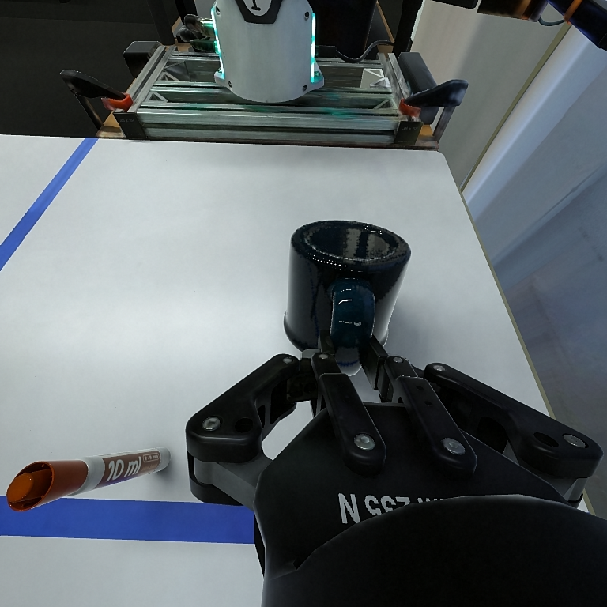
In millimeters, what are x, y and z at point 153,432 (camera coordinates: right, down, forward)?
(-135, 116, 218)

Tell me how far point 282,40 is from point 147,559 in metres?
0.588

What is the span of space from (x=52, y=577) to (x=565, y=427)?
32.5cm

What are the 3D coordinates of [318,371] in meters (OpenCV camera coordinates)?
(0.007, 0.031, 0.110)

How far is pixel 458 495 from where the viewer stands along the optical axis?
0.062 metres

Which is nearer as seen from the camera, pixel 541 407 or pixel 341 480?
pixel 341 480

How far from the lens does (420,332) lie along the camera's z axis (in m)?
0.269

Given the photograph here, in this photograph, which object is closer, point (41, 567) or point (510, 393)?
point (41, 567)

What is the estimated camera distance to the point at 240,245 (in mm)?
320

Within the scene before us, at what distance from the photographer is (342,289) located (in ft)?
0.485

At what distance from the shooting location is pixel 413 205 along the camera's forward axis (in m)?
0.363

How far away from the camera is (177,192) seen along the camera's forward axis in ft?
1.197

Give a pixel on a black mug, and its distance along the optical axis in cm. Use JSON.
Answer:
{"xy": [347, 255], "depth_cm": 17.4}

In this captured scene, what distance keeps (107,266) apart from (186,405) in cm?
20.6

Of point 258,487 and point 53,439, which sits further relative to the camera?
point 53,439

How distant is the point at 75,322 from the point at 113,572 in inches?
8.89

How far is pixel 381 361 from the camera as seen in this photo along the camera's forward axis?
13.3cm

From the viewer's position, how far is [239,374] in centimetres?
24.4

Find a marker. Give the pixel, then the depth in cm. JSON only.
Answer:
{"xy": [109, 464], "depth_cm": 14.2}
